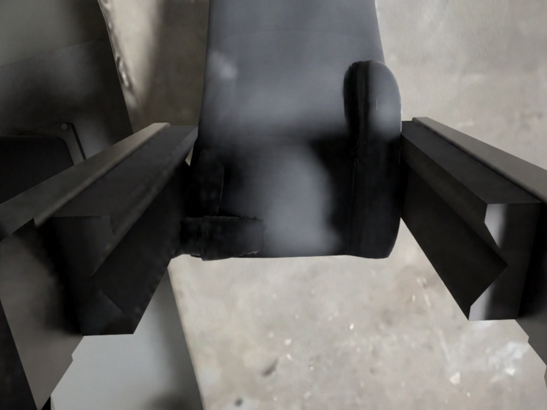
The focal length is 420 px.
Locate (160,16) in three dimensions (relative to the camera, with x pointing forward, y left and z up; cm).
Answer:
(22.7, 6.0, 10.1)

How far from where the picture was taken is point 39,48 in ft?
2.463

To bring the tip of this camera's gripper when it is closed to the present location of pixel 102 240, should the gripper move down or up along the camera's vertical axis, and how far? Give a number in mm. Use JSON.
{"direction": "down", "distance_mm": 19}

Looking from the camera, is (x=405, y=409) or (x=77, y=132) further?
(x=77, y=132)

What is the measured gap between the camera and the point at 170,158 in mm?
85

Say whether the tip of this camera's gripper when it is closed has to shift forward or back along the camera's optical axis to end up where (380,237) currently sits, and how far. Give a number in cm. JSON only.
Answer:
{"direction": "back", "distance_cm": 2.4}

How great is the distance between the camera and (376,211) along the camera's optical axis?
0.306ft

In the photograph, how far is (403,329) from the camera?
25.3 centimetres

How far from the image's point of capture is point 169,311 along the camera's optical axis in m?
0.823

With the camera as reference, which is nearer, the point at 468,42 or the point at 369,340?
the point at 468,42

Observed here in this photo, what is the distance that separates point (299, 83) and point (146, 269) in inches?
2.40

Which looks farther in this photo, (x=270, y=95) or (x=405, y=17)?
(x=405, y=17)

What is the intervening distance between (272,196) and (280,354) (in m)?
0.182

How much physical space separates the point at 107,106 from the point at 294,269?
1.917ft

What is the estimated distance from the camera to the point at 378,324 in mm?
253

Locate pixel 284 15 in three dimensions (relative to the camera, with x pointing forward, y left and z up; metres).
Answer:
(0.111, -0.003, 0.051)

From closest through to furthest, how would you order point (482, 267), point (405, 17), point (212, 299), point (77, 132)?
point (482, 267)
point (405, 17)
point (212, 299)
point (77, 132)

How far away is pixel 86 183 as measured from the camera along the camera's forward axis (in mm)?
67

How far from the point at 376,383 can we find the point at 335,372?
0.028 metres

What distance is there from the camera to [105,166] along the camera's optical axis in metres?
0.075

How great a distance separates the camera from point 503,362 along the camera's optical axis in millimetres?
256

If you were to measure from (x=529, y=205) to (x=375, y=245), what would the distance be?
0.045 meters

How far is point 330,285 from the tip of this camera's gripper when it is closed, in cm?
14.8

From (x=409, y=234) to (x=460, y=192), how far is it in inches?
7.45

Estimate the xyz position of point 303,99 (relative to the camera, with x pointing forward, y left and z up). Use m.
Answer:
(0.105, -0.008, 0.027)

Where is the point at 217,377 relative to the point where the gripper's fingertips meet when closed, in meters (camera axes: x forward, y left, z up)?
(0.140, 0.039, -0.121)

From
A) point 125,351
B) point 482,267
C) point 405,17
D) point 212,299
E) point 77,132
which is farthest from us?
point 125,351
